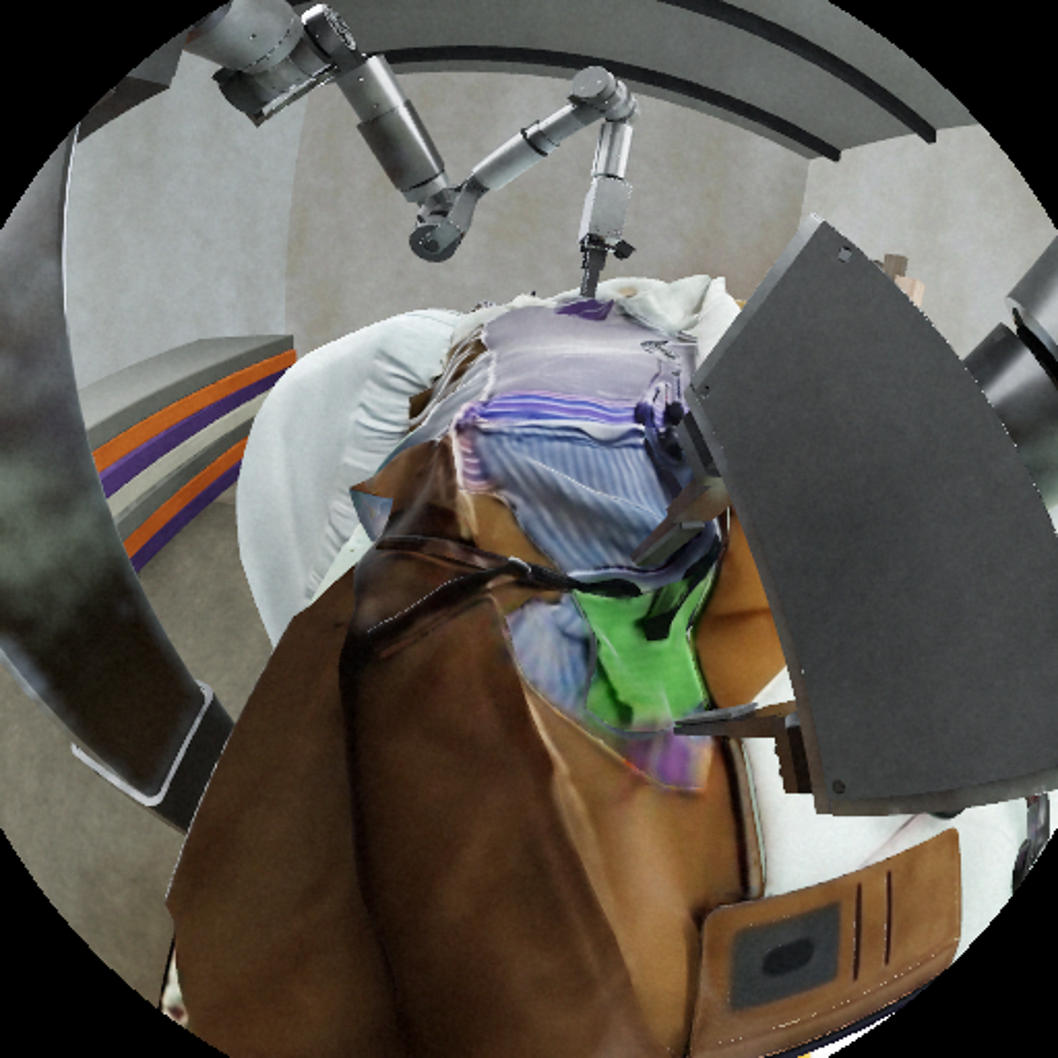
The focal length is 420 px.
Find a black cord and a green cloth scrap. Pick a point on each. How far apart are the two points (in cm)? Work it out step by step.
Black cord: pixel (426, 546), depth ~ 19.1 cm
Green cloth scrap: pixel (641, 699), depth ~ 17.8 cm
Gap in the image plane ~ 12.3 cm
Depth gap = 19.1 - 17.8 = 1.3 cm
Straight-line distance = sqrt(gap in the image plane**2 + depth gap**2) = sqrt(12.3**2 + 1.3**2) = 12.4 cm
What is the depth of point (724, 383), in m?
0.121
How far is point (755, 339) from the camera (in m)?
0.105
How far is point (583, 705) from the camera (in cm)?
17.4
